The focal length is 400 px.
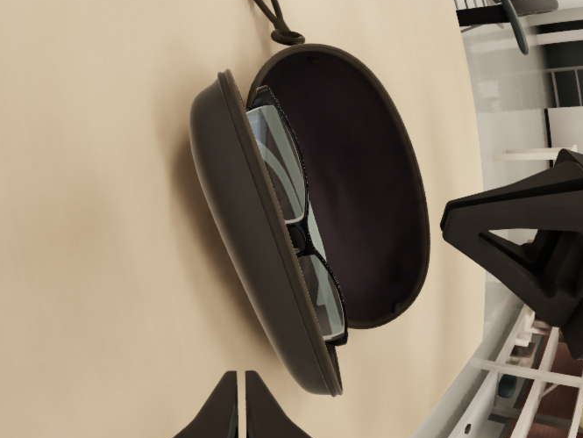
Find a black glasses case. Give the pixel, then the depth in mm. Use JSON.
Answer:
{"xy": [376, 182], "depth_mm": 230}

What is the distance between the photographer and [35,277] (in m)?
0.12

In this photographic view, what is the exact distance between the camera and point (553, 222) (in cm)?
14.7

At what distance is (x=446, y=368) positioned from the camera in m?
0.43

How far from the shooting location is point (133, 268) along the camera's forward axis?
0.512 feet

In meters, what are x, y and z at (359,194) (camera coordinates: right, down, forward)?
(0.041, -0.015, 0.237)

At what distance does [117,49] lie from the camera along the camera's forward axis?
14.8cm

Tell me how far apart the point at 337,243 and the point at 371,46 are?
0.528 feet

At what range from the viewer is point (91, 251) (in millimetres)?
142

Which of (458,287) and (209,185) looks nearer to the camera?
(209,185)

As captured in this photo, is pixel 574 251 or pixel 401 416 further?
pixel 401 416

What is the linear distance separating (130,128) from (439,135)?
0.32m

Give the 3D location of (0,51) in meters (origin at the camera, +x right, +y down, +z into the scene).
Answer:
(-0.104, -0.065, 0.112)

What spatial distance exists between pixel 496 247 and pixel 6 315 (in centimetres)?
21.3

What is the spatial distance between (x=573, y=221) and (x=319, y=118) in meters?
0.14

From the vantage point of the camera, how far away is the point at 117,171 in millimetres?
151

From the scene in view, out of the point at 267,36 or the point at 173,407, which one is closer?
the point at 173,407

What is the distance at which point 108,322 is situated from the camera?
14.7 centimetres
